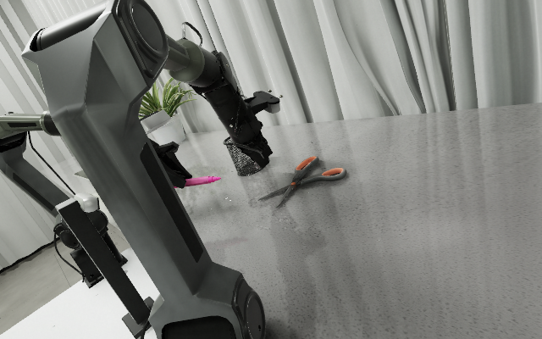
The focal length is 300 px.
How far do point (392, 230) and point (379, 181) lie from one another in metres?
0.138

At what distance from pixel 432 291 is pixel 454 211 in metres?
0.137

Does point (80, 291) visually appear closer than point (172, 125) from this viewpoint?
Yes

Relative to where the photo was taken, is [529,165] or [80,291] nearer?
[529,165]

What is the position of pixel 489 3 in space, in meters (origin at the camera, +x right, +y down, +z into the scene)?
(0.418, -0.317, 0.567)

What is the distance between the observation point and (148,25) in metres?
0.249

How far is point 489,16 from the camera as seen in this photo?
575 millimetres

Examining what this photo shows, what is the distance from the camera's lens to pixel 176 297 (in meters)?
0.265

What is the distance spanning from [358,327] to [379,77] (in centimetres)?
68.4

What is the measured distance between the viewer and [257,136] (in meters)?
0.577

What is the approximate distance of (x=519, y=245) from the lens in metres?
0.306

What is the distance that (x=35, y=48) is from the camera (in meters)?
0.246

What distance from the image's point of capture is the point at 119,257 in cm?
77.6

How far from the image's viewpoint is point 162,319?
27.8 cm

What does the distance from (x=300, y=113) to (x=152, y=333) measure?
0.776 m

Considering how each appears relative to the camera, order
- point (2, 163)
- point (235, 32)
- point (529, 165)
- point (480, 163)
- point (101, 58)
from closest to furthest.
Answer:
1. point (101, 58)
2. point (529, 165)
3. point (480, 163)
4. point (2, 163)
5. point (235, 32)

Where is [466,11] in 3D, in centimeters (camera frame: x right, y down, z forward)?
(41.0, -33.1, 62.0)

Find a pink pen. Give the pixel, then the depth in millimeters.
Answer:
(206, 179), 584 millimeters
